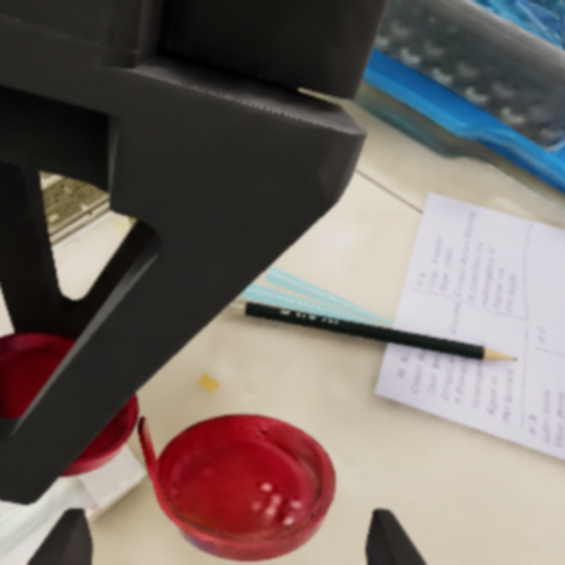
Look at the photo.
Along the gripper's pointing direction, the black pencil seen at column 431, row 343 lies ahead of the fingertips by 146 millimetres.
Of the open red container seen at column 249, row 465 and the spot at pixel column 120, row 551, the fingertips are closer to the open red container seen at column 249, row 465.
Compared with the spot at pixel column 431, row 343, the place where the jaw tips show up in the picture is lower.
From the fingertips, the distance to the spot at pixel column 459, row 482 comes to 173 millimetres.
